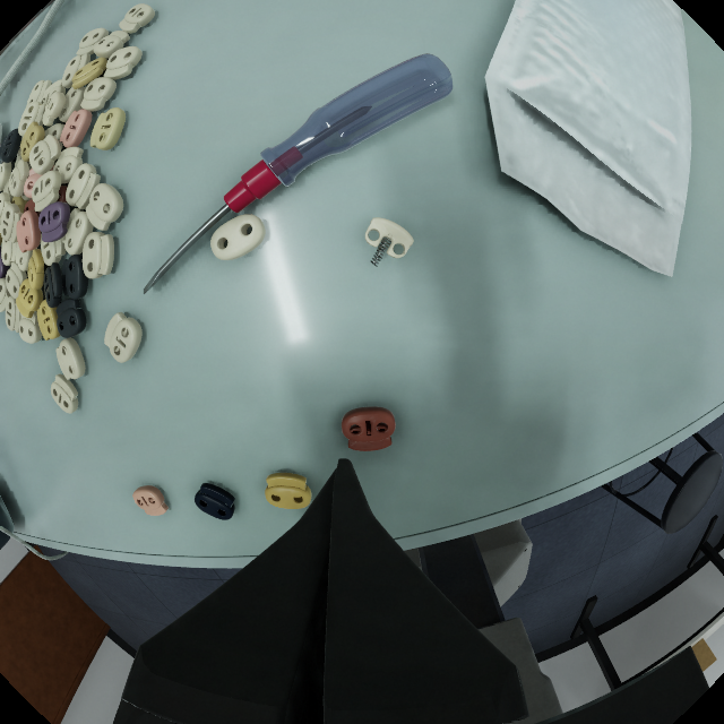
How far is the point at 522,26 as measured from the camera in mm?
67

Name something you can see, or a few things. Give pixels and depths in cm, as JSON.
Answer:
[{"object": "white cord lock", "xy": [70, 362], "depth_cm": 10.8}, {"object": "dark cord lock", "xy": [67, 326], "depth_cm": 10.3}, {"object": "white paper packaging", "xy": [587, 123], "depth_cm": 7.9}]

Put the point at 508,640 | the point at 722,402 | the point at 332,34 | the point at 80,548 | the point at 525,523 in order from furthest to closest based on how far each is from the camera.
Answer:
the point at 525,523 → the point at 508,640 → the point at 80,548 → the point at 722,402 → the point at 332,34

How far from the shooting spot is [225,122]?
9.0cm

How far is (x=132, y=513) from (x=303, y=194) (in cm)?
18.3

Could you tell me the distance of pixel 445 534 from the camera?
139 mm

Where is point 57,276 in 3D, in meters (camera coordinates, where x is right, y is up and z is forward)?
(-0.132, 0.037, 0.095)

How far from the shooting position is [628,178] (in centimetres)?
8.7

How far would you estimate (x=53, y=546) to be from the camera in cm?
16.1

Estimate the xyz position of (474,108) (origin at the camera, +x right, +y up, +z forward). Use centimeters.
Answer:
(4.1, 9.2, 8.9)

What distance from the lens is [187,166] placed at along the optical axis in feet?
0.31

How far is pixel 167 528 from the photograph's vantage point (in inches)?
5.57

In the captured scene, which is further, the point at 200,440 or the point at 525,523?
the point at 525,523

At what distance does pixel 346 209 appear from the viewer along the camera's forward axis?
3.98 inches

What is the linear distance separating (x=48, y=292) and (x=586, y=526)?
69.88 inches

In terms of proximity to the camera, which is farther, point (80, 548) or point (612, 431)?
point (80, 548)

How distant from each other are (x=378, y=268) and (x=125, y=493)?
0.17 metres

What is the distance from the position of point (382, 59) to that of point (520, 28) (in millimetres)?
57
